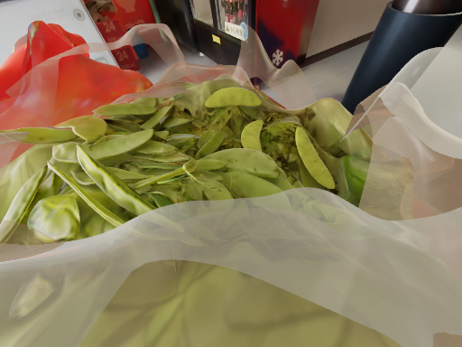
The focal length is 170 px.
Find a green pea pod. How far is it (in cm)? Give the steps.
Position in the image: (254, 134)
Endpoints: (240, 134), (259, 135)
Span in pixels = √((259 − 240)² + (135 − 134)²) = 19 px
Physical span ≈ 2.4 cm
Distance from the camera = focal length × physical span ÷ span in pixels = 170 × 2.4 ÷ 19 = 21.5 cm
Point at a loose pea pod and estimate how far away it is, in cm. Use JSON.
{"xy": [120, 109], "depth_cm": 20.3}
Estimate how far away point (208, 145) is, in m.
0.189
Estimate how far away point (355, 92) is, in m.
0.529
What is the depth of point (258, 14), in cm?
126.3
